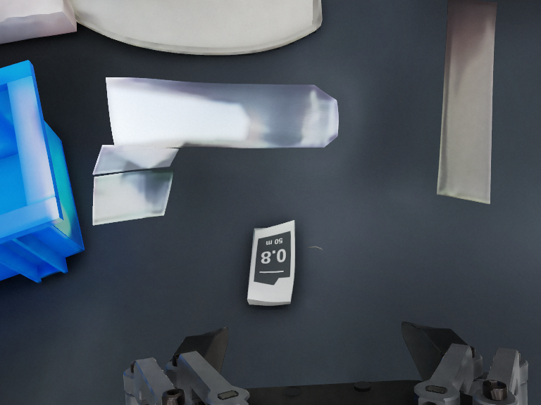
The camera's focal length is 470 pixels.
lens-to-small white box at column 270, row 259 distance	32 centimetres
the translucent strip at column 466, row 72 z distance from camera	39 centimetres
depth of the clear plastic packet at column 227, row 116	38 centimetres
pixel column 430, row 34 distance from viewpoint	41 centimetres
depth to the small translucent packet at column 126, row 197	36 centimetres
